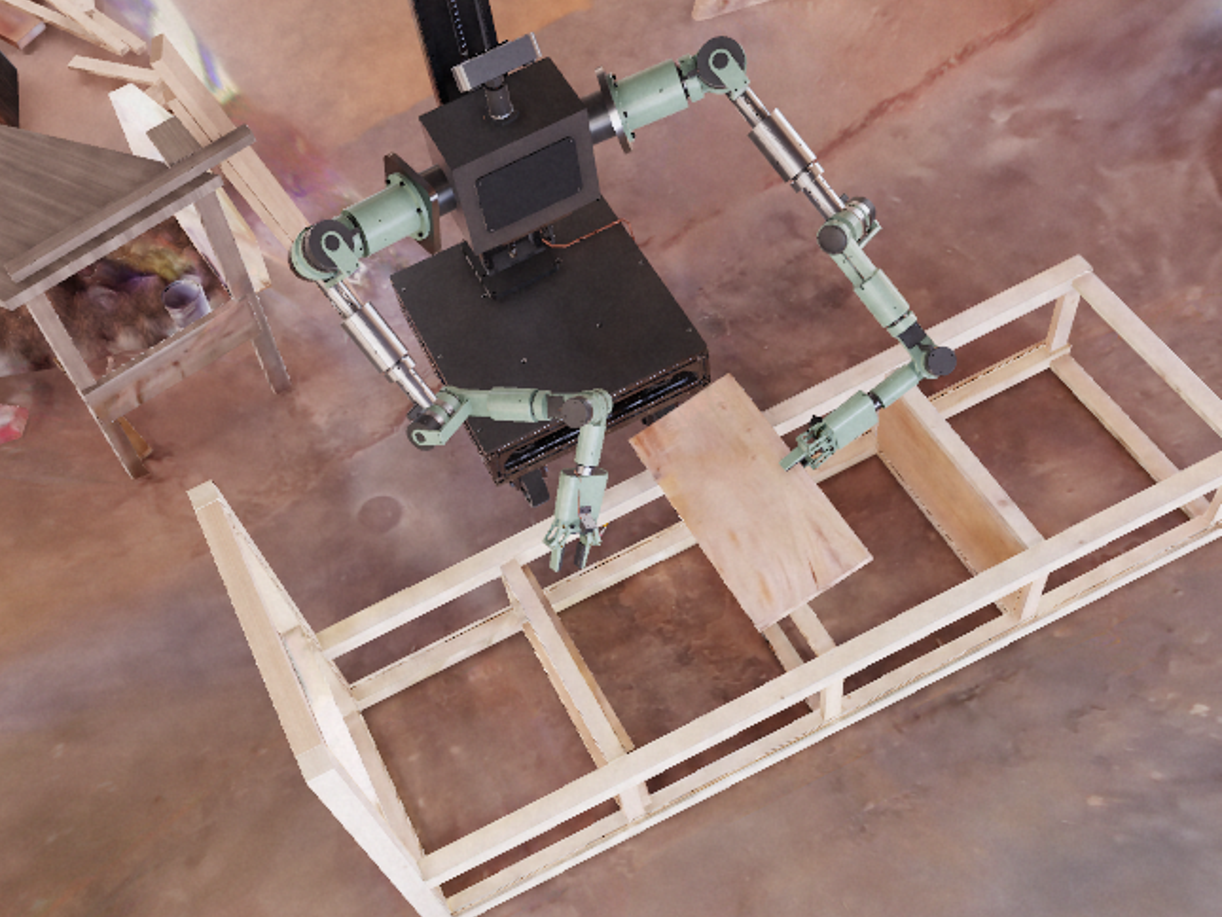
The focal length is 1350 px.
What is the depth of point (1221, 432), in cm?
264.6
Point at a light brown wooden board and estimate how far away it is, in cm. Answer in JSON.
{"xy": [789, 542], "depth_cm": 259.1}
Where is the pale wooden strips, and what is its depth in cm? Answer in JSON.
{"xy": [196, 93], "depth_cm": 273.8}
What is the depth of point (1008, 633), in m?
2.795
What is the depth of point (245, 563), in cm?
219.4
